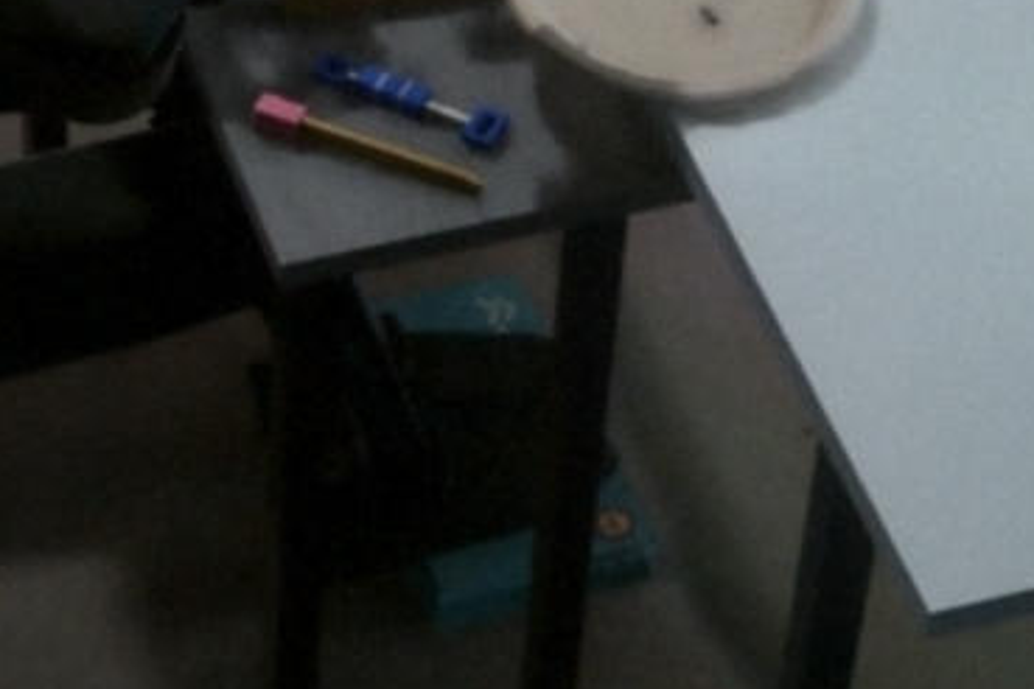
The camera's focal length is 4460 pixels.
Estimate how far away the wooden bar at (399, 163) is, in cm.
272.4
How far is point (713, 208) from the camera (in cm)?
262.4
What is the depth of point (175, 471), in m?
3.437
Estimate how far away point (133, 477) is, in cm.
343.3
